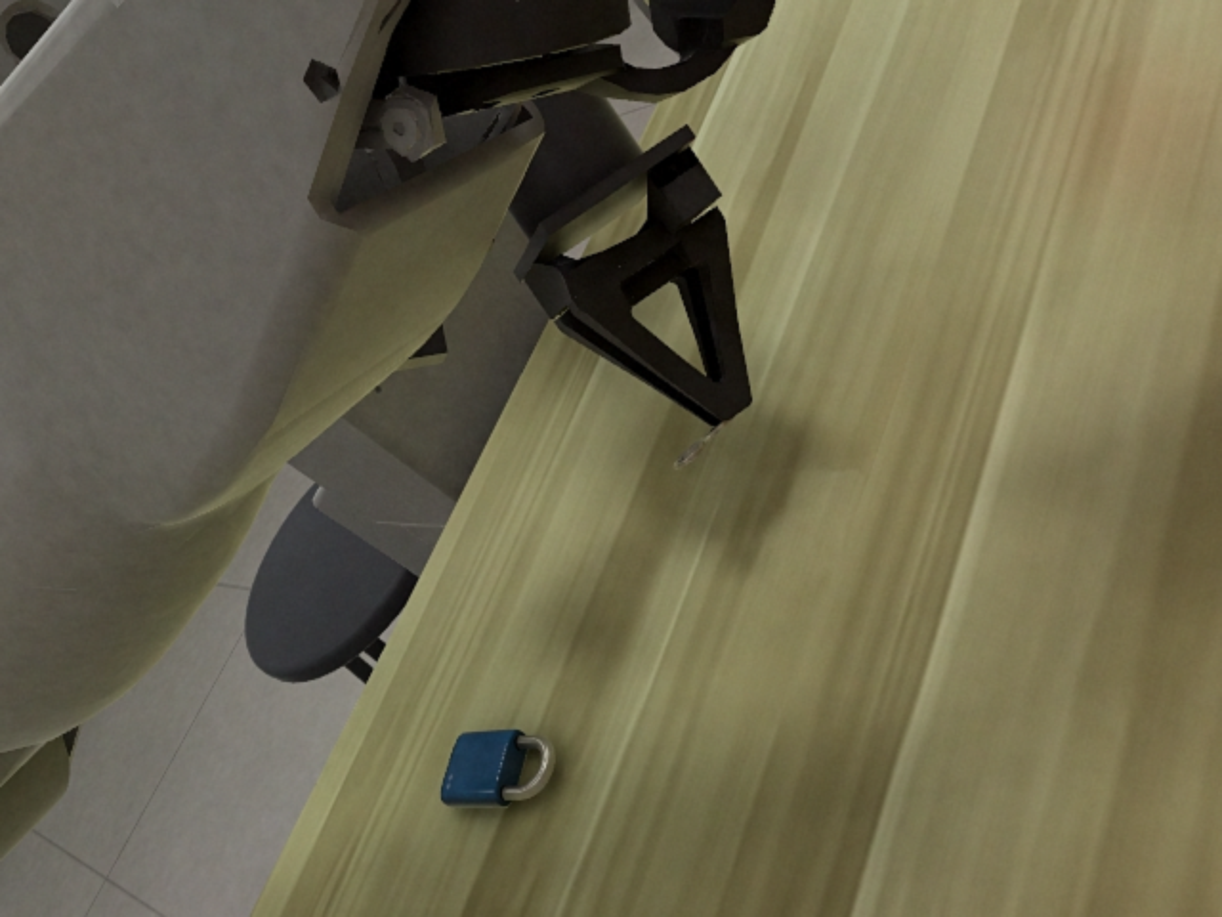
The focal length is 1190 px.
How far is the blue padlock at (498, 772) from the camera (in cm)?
52.7
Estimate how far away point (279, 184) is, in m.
0.22
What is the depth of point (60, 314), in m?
0.26
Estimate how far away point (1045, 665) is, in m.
0.39
